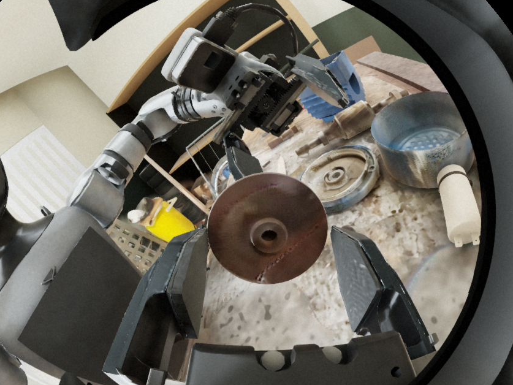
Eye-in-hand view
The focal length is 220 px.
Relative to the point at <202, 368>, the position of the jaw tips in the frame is higher.
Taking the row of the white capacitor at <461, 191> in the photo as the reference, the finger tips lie below it.
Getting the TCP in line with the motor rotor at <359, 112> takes 15.4 centimetres to the right and 5.4 centimetres up.
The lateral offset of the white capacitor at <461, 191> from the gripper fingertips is 16.1 centimetres to the right.
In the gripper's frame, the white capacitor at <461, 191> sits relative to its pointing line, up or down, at 1.9 centimetres up.
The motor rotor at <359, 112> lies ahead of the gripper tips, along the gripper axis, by 23.4 centimetres.
